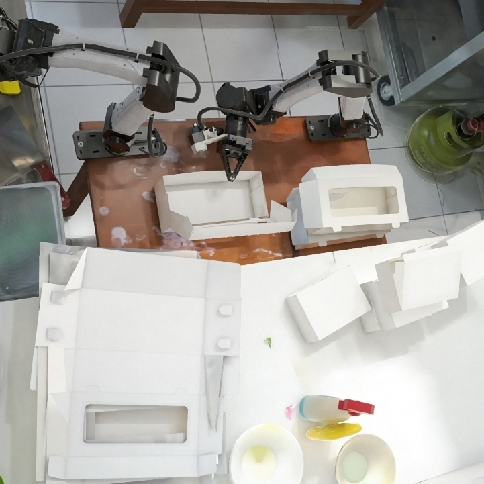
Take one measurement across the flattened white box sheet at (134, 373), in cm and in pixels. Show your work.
True size ≈ 43.9 cm
Edges: (131, 477), (139, 253)
Size in the image = sqrt((139 - 131)^2 + (477 - 253)^2) = 224 px
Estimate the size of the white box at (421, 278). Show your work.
True size ≈ 18.7 cm
Edges: (380, 288), (460, 269)
Size in the image = sqrt((460 - 380)^2 + (288 - 269)^2) = 82 px
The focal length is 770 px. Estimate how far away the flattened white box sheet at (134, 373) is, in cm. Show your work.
Distance from the camera = focal length * true size / size in the image = 770 * 43.9 / 224 = 150.9 cm
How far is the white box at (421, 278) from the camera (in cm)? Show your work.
Distance from the camera = focal length * true size / size in the image = 770 * 18.7 / 82 = 175.6 cm
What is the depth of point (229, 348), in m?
1.58
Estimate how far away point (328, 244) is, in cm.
205.1
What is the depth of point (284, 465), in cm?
168.1
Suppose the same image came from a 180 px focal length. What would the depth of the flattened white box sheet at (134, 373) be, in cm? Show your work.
Distance from the camera = focal length * true size / size in the image = 180 * 43.9 / 224 = 35.3 cm
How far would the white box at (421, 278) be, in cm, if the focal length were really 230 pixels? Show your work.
Distance from the camera = focal length * true size / size in the image = 230 * 18.7 / 82 = 52.5 cm
